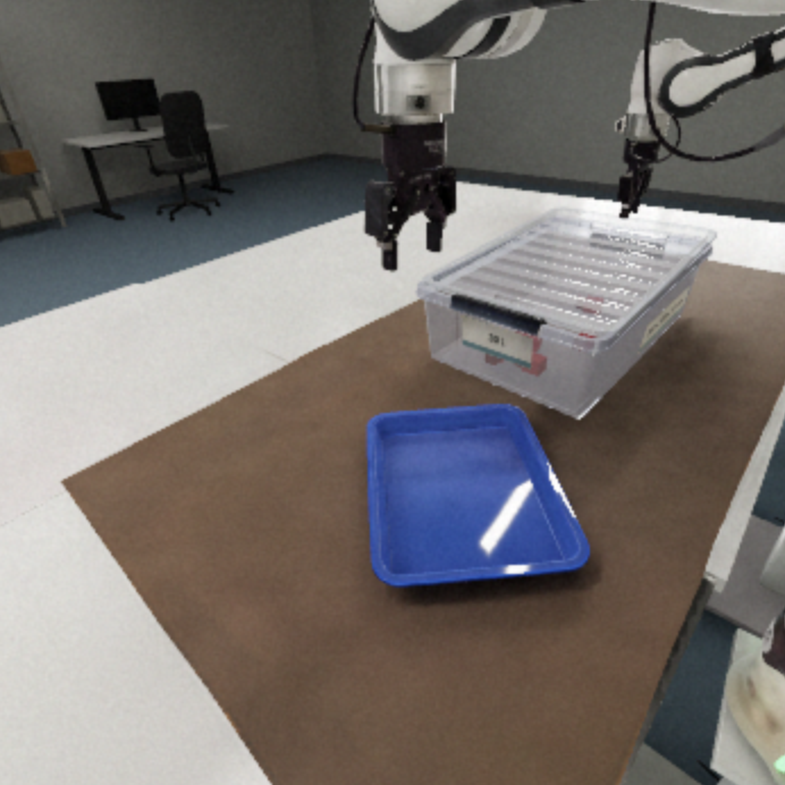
Question: the blue tray located at (432, 518) how wide
Answer: 10.6 inches

Question: How far does the blue tray located at (432, 518) lie from the point of view of this shot?
Answer: 27.6 inches

Question: Estimate the true distance between the blue tray located at (432, 518) and the clear plastic box located at (561, 368).
Answer: 13.3 inches

Question: Range to the clear plastic box located at (561, 368)?
Answer: 33.0 inches

